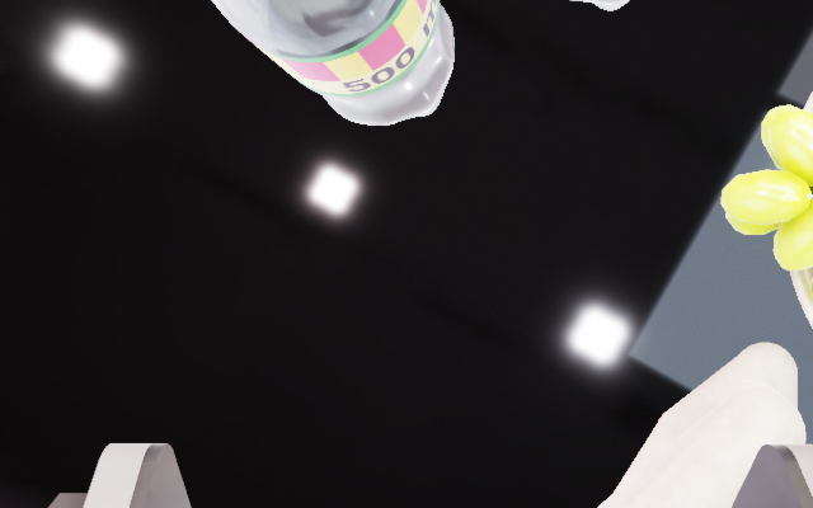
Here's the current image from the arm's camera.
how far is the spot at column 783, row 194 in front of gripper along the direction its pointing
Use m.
0.159 meters
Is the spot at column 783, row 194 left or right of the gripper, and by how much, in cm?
11.9 centimeters right
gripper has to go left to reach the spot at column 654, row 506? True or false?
false
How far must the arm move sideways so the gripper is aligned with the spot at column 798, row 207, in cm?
12.4 centimeters right
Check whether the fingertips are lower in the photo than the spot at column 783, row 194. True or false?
true
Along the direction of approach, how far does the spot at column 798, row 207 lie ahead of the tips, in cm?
15.7 centimeters
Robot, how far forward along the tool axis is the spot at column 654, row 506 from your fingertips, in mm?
45 millimeters
